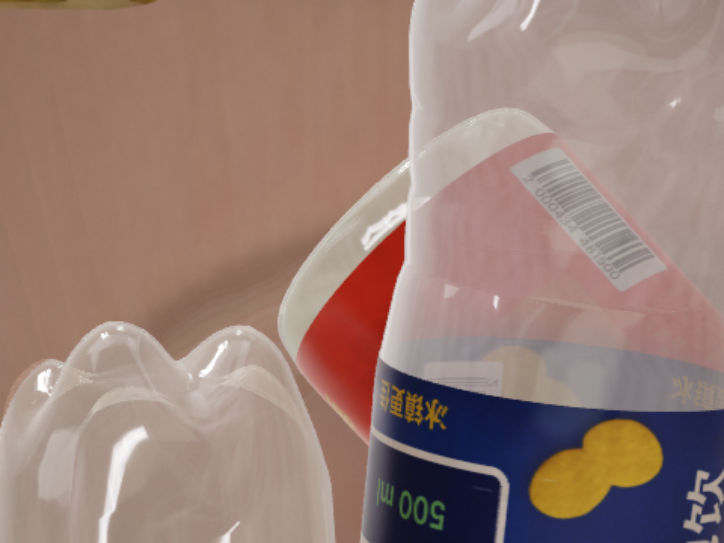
Depth to the point at (655, 478), please. Answer in inches. Answer: The image puts the point at (655, 478) at a depth of 18.5in.
The point at (382, 303) farther than the point at (518, 441) by in inches? Answer: The front-to-back separation from the point at (518, 441) back to the point at (382, 303) is 2.8in.
Please tell me the depth of the point at (643, 412) as seen from the camera. Answer in inches. Answer: The image puts the point at (643, 412) at a depth of 18.4in.
I'm trying to figure out if the point at (326, 368) or the point at (691, 528) is closer to the camera. Which? Answer: In the comparison between the point at (326, 368) and the point at (691, 528), the closer to the camera is the point at (691, 528).
